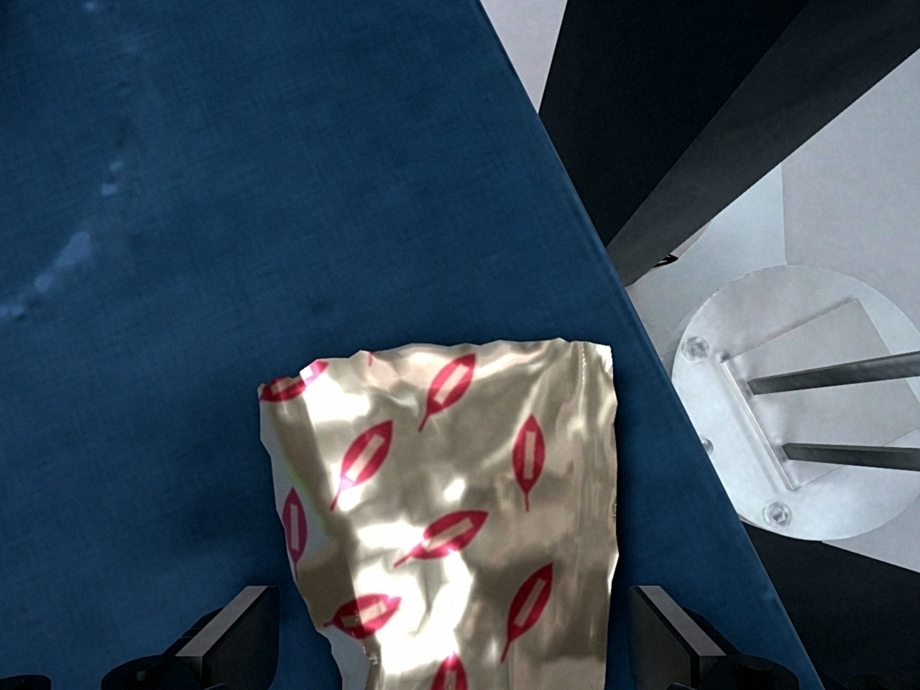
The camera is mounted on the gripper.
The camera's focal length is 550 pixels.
Question: distance camera the surface at column 679, row 49
[inches]
Answer: Somewhere near 11.0 inches.

Question: Where does the surface at column 713, row 515 sit relative to the end effector, in its frame, along all three axes, in inches?
Answer: That's 2.8 inches to the right, 0.9 inches up and 0.4 inches forward.

Question: Based on the wrist camera, what up or down move of the end effector aligns it with the surface at column 679, row 49, in inches?
Answer: I'd say 9.0 inches up.

Question: alignment move for the surface at column 33, row 238, in inches?
Answer: 4.9 inches to the left and 4.0 inches up, then it's aligned.

Question: Which way, and how far, should the hand shift sideways to be centered on the surface at column 679, row 49, in inches?
Answer: Looks like 4.5 inches to the right.

Question: If the hand keeps moving straight where it points, how far until the fingertips are level with the surface at column 33, row 238, in inches?
Answer: 0.7 inches more.

